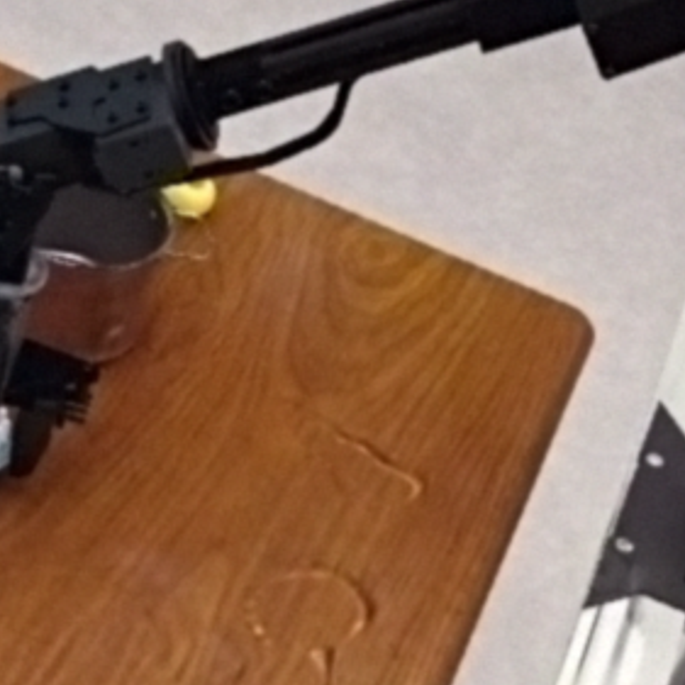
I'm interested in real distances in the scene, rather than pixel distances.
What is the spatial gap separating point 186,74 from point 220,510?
0.842ft

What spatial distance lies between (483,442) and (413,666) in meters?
0.171

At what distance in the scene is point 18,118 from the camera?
3.063 feet

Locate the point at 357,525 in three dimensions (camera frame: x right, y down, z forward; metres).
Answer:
(0.007, 0.088, 1.114)

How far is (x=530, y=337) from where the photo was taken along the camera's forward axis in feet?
4.156

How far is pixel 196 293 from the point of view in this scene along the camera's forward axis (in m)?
1.218

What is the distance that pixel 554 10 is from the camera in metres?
0.906

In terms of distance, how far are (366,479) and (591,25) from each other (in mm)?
343

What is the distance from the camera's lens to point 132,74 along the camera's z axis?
0.931m

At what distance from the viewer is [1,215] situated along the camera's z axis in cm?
95.5

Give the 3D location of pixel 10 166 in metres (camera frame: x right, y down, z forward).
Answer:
(-0.134, -0.071, 0.934)

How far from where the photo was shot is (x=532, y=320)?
1279mm

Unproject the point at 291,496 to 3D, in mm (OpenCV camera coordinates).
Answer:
(-25, 74, 1118)

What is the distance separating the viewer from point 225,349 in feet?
3.900

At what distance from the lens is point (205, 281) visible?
1.228 m

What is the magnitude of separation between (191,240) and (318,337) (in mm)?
94
